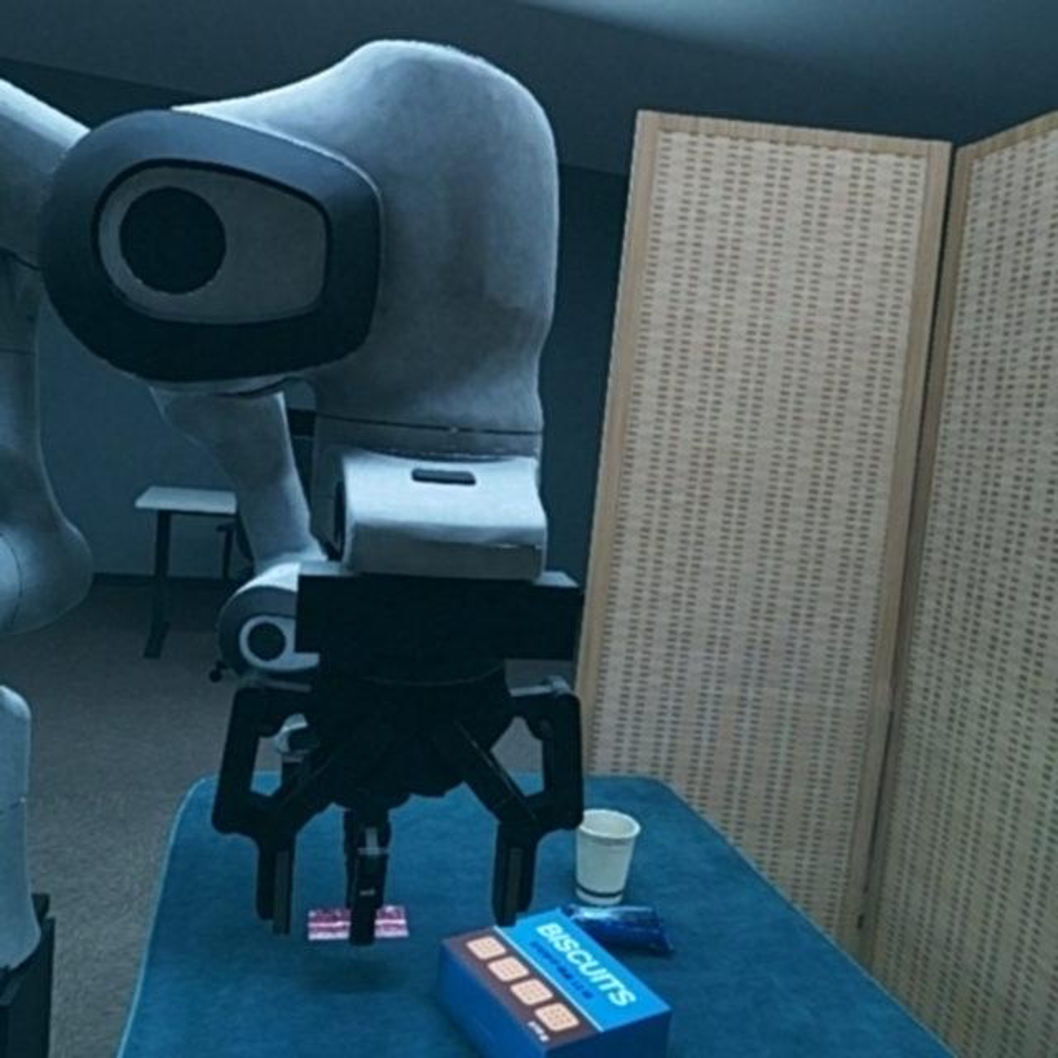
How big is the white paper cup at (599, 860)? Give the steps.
Real span ≈ 10.4 cm
Edges: (589, 902), (613, 811)
Span in the image = √((613 − 589)² + (902 − 811)²) = 94 px
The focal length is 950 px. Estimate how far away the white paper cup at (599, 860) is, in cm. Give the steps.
Depth = focal length × real span / span in the image = 950 × 10.4 / 94 = 105.1 cm
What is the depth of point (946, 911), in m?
1.34
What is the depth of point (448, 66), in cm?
31.8
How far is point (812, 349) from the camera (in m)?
1.42
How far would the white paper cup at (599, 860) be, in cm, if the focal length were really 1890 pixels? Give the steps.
Depth = focal length × real span / span in the image = 1890 × 10.4 / 94 = 209.1 cm
